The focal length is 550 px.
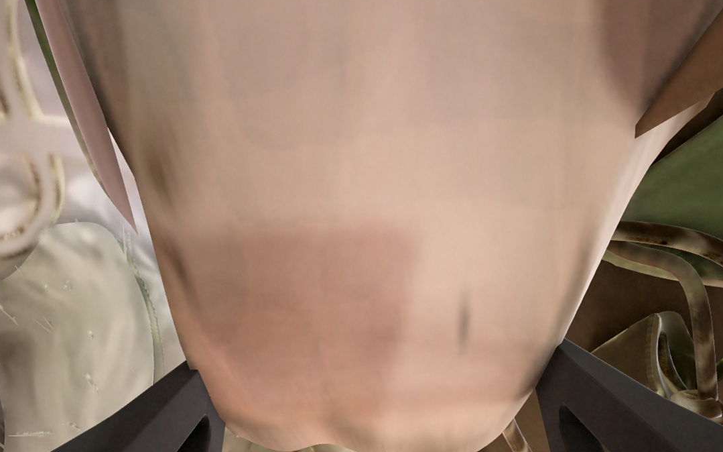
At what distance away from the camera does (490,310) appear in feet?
0.298

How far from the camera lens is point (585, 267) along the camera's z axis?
0.275 ft

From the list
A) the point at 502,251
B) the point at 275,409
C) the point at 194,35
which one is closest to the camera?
the point at 194,35

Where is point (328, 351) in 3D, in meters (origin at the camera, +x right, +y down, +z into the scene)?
(-0.006, 0.022, 0.095)

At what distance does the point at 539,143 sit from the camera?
0.067m

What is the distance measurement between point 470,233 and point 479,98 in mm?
22

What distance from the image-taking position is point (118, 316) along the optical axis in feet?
0.602

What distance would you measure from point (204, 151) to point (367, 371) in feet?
0.181

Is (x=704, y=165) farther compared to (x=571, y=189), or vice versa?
(x=704, y=165)

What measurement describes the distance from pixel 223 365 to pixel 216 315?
15 millimetres

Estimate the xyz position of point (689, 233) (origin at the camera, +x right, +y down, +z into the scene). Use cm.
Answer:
(9.7, 0.2, 16.4)

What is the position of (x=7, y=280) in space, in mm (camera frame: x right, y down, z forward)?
(-129, 20, 196)

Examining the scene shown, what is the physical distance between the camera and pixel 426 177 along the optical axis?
0.225 feet

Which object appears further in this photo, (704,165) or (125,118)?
(704,165)

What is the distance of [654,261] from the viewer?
17.7 centimetres

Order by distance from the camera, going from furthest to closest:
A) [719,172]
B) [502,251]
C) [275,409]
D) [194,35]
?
[719,172], [275,409], [502,251], [194,35]

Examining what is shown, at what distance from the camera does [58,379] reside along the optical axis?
0.188 meters

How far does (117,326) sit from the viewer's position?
0.600 ft

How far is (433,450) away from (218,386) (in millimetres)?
59

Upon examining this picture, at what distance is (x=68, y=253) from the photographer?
190mm

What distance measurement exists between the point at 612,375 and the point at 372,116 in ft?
0.198

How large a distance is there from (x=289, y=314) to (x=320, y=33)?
4.8cm
